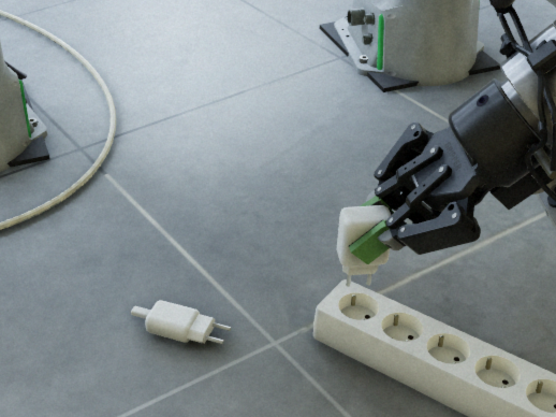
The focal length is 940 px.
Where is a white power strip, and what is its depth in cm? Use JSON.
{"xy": [408, 358], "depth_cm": 80.0}
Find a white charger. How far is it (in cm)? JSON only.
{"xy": [355, 223], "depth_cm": 78.1}
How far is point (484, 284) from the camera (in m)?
0.915
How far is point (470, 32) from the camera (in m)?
1.225
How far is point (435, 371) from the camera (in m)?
0.786
